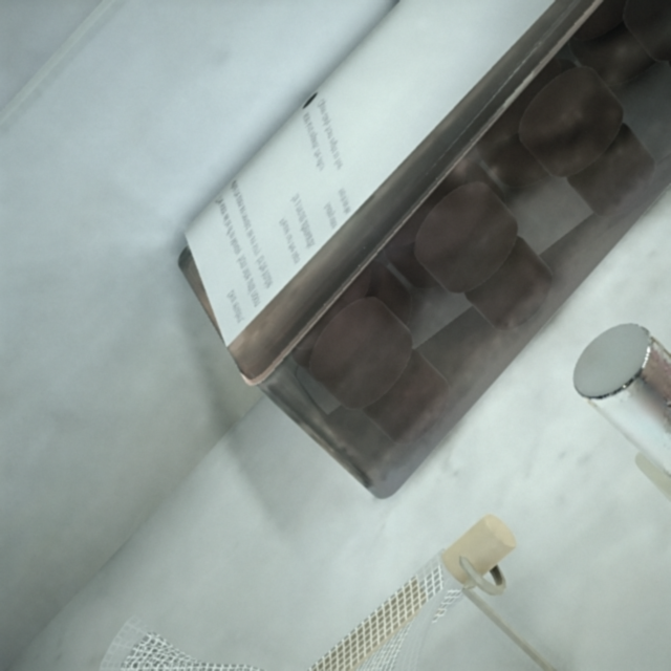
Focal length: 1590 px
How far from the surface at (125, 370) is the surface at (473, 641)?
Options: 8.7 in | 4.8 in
8.7 in

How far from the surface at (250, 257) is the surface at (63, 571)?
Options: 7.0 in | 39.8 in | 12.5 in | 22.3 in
7.0 in

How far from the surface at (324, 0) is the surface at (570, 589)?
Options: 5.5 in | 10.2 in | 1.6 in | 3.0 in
10.2 in

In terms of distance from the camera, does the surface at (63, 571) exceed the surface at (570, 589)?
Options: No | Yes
Yes

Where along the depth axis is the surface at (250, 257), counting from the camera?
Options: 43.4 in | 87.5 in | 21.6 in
21.6 in

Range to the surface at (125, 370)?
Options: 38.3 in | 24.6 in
24.6 in

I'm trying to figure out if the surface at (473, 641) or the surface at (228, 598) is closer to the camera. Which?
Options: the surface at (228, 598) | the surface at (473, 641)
the surface at (473, 641)

